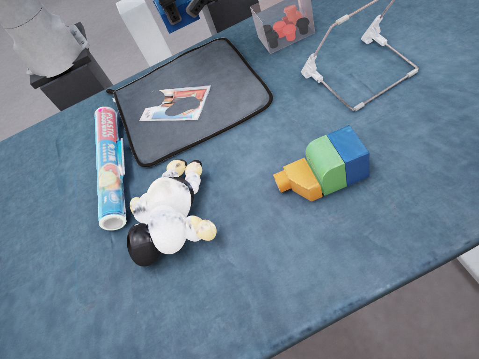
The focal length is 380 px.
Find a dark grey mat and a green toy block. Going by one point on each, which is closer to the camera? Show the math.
Dark grey mat: at (153, 146), depth ≈ 75.1 cm
Green toy block: at (331, 178), depth ≈ 56.0 cm
Depths: 56.0 < 75.1
Closer: green toy block
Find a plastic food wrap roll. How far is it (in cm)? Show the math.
Position in the image: (108, 135)
Edges: (96, 168), (124, 167)
Size in the image = √((124 - 96)² + (168 - 167)²) = 28 px
Physical size ≈ 5.3 cm
Depth = focal length · physical size / size in the image = 380 · 5.3 / 28 = 71.9 cm
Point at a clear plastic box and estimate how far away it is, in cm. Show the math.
Position in the image: (279, 15)
Edges: (256, 29), (312, 14)
Size in the image = √((312 - 256)² + (29 - 14)²) = 58 px
Physical size ≈ 12.5 cm
Depth = focal length · physical size / size in the image = 380 · 12.5 / 58 = 81.9 cm
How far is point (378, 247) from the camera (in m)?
0.524
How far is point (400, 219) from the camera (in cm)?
53.7
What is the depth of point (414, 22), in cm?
75.6
